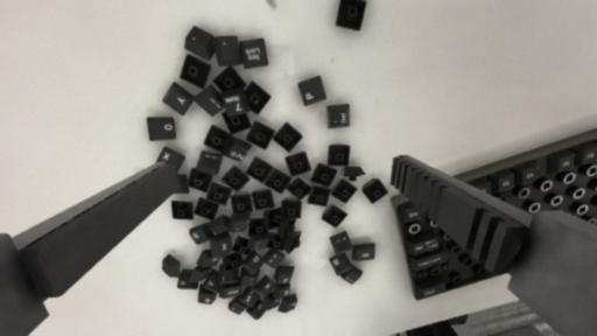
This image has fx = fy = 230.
> Work out how far the loose black keycap at 313,96 is from the spot at 357,254. I need it in cm. Roughly is fine.
Measured in 3D, the distance from the loose black keycap at 313,96 to the spot at 357,254 is 15cm.
> distance camera the loose black keycap at 313,96
I need it in cm. Roughly is fine.
The loose black keycap at 313,96 is at a depth of 17cm.
> How far from the camera would you say the spot at 168,118 is in cm? Roughly is fine.
The range from the camera to the spot at 168,118 is 18cm.
> Distance from the spot at 224,62 to the spot at 202,64 in cm? Roughly is fine.
The distance from the spot at 202,64 to the spot at 224,62 is 2cm.
> What is the depth value of the spot at 583,167 in cm? Roughly is fine.
The image puts the spot at 583,167 at a depth of 20cm.
